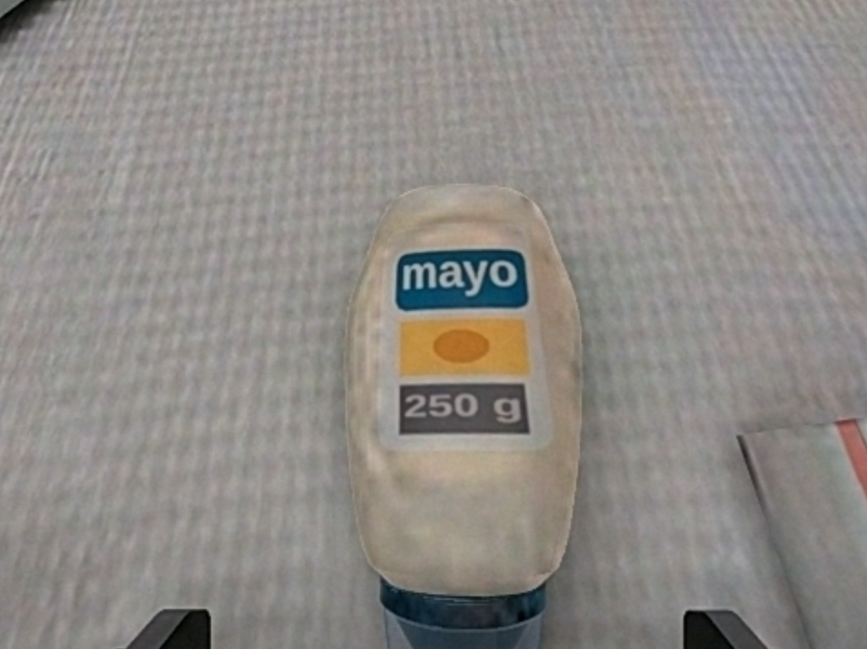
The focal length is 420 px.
Tell me how far into the scene the mayonnaise bottle located at 428,515 sits, measured from the camera.
Answer:
0.10 metres
Okay, and how long is the mayonnaise bottle located at 428,515?
Answer:
0.11 metres
Any idea how wide the mayonnaise bottle located at 428,515 is?
Answer:
0.07 metres
